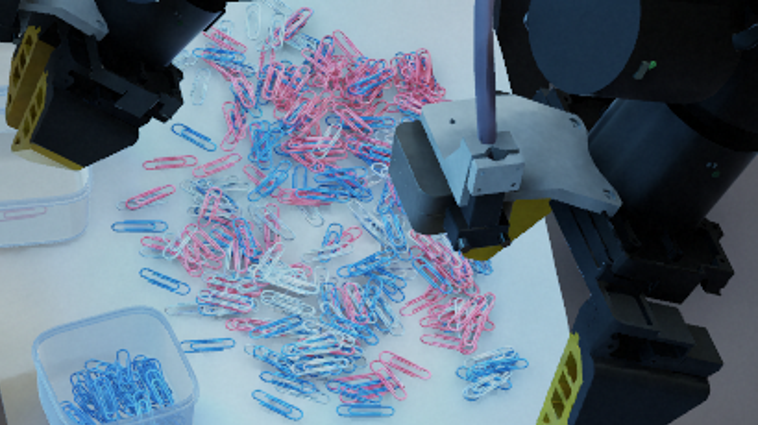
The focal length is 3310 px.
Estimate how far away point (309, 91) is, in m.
1.907
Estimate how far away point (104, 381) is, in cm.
175.0
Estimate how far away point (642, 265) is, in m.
1.277
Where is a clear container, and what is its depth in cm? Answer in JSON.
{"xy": [95, 340], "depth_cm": 175.5}
